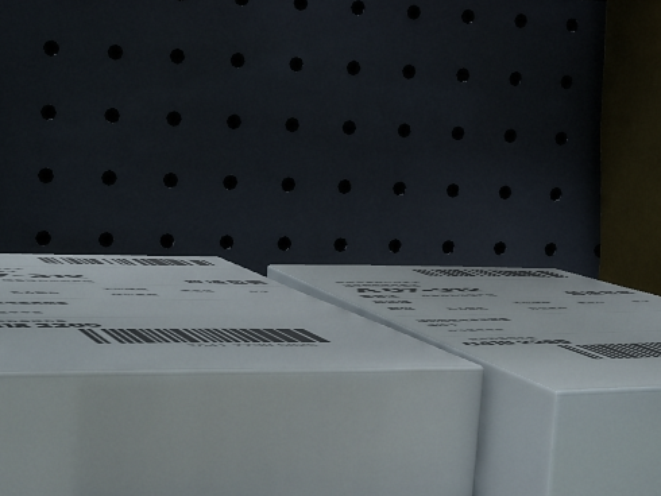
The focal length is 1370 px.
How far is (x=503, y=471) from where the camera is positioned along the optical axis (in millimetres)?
290

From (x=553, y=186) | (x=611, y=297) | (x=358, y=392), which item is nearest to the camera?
(x=358, y=392)

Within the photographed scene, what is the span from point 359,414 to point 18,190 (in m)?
0.293

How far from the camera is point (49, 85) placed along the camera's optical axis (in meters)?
0.540

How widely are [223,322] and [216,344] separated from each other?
1.02 inches

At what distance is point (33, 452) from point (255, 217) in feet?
1.040

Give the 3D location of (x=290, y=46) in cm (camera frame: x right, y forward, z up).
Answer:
(-1.7, 56.9, 8.4)

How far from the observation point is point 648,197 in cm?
54.5

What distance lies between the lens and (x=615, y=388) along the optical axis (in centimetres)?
27.8

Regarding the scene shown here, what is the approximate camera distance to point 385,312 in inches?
13.76

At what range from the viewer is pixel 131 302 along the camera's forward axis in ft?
1.123

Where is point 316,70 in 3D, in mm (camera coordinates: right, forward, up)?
(-6, 574, 74)

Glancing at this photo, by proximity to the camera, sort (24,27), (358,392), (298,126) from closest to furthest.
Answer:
(358,392) → (24,27) → (298,126)

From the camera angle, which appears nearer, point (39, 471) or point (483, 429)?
point (39, 471)

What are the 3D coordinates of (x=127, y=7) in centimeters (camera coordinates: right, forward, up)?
(-8.1, 54.5, 9.6)

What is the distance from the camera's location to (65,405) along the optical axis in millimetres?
265

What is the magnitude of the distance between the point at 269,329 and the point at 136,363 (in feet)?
0.169

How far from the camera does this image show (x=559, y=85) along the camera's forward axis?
24.01 inches

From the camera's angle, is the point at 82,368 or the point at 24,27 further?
the point at 24,27

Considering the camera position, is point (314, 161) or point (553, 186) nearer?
point (314, 161)

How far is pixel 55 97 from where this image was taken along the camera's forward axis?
542mm

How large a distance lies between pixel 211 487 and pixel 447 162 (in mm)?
341

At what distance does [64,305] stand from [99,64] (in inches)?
9.15
